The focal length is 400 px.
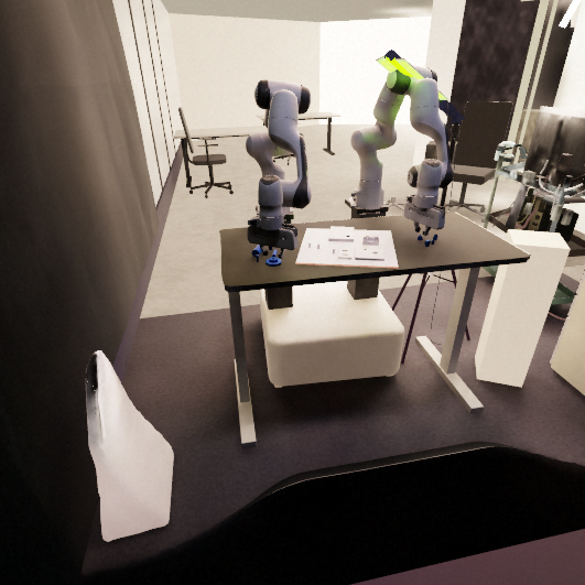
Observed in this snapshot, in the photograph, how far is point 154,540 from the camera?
1.450m

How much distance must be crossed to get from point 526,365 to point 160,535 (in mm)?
1867

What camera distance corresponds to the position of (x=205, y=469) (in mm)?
1710

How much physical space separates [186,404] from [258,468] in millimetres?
556

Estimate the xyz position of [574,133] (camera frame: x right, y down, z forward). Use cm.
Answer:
(158.0, -89.0, 228.1)

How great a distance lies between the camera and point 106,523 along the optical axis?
4.581ft

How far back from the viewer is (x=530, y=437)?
1.838m

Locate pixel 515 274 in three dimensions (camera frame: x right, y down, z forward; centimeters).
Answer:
(102.9, -8.2, 186.8)

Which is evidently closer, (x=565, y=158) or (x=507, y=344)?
(x=507, y=344)

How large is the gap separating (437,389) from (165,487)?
1.415 m

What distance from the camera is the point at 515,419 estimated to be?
193.7cm

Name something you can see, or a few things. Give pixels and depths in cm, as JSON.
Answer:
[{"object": "white task board", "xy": [366, 253], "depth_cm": 157.3}, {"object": "tall white box", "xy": [519, 338], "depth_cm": 200.5}]

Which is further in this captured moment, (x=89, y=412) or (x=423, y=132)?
(x=423, y=132)

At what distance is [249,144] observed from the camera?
181.4 centimetres

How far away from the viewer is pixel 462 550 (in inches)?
55.50

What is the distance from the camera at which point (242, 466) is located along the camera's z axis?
1.723 metres

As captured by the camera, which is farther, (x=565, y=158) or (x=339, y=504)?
(x=565, y=158)

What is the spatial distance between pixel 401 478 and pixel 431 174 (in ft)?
4.065
